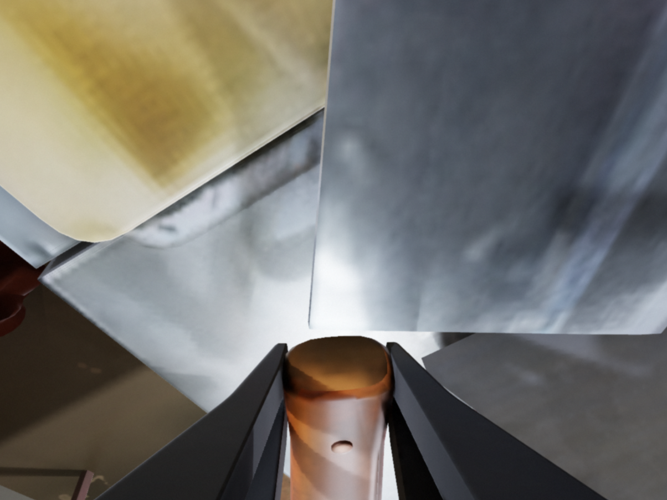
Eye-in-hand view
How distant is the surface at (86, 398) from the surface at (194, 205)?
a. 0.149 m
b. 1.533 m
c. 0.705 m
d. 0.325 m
b.

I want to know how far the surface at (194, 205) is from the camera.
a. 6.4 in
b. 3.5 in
a.

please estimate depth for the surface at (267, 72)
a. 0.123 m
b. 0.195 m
a.

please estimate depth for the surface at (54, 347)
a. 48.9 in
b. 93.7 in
a.

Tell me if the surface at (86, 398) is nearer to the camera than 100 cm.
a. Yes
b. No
b.

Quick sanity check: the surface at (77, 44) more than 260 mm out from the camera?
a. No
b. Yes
a.

